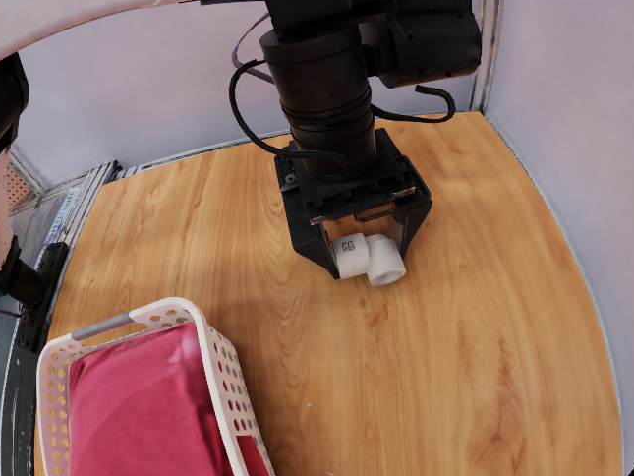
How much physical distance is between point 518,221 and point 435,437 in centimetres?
24.1

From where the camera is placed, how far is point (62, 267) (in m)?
0.34

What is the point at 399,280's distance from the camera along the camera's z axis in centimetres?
26.0

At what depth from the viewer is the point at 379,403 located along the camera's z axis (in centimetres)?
20.3

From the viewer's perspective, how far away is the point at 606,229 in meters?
0.20

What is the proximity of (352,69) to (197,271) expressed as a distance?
0.26 metres

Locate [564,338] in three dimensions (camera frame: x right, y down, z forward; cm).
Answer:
(24.3, 10.1, 19.2)

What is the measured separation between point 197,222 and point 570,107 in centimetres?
48.9

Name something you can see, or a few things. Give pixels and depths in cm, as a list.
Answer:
- white pipe fitting [388, 260]: 23.5 cm

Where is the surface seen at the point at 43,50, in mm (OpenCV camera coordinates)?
(-473, -322, 244)

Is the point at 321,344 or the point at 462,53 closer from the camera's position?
the point at 462,53

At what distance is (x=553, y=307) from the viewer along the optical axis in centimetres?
21.1

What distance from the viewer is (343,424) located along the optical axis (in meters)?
0.20

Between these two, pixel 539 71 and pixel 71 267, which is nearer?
pixel 539 71

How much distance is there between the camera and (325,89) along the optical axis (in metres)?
0.14

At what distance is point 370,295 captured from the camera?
0.844ft

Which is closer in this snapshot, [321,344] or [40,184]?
[321,344]

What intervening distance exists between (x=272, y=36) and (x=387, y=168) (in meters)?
0.12
